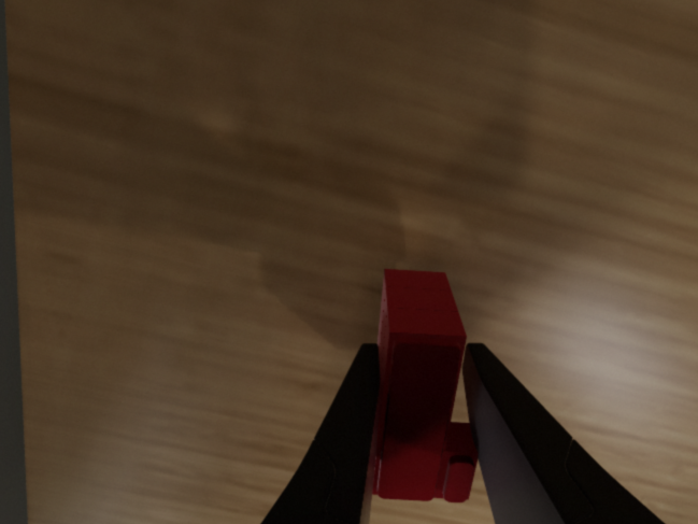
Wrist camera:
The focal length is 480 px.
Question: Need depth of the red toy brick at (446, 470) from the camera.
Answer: 11.4 cm

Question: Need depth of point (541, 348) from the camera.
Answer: 15.2 cm

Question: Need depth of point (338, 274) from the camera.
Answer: 14.2 cm

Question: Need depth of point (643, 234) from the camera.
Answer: 13.4 cm

